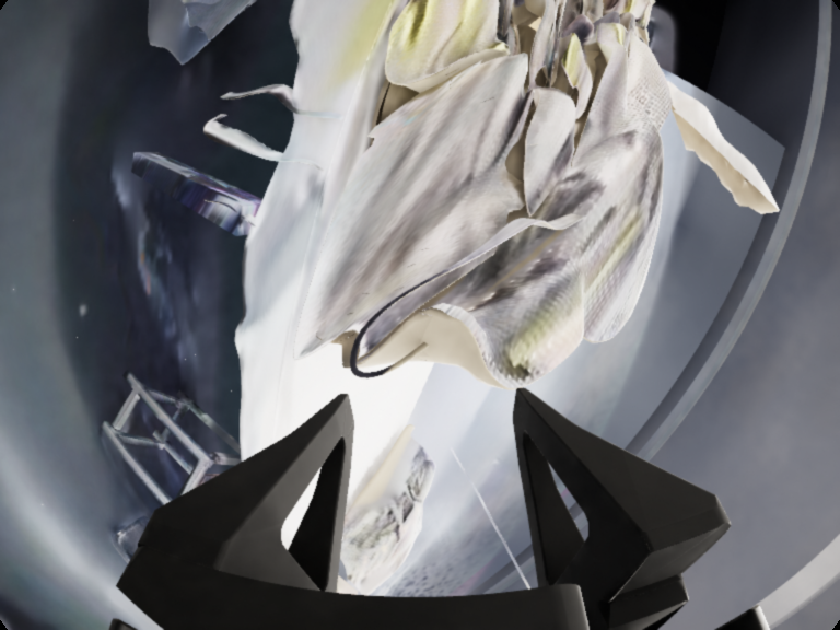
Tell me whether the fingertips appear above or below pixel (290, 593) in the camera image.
The fingertips appear above pixel (290, 593) in the camera image.
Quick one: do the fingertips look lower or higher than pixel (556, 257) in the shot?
The fingertips are lower in the shot.
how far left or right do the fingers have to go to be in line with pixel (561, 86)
Looks like 145 mm right.
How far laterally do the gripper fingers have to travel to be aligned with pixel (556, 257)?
It's 101 mm right.
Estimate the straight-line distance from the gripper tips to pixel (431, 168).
About 247 mm.
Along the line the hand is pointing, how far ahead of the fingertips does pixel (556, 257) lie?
168 mm along the approach axis.
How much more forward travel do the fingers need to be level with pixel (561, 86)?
That'd be 303 mm.
